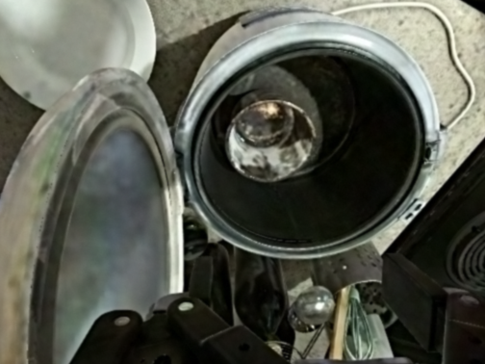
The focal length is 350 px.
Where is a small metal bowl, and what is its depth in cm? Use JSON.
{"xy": [282, 129], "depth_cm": 48.9}
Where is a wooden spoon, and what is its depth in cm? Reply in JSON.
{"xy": [340, 310], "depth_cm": 50.9}
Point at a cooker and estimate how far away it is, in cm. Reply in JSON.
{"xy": [86, 162], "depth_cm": 16.7}
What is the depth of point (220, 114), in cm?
47.7
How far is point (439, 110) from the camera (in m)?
0.567
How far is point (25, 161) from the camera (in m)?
0.134
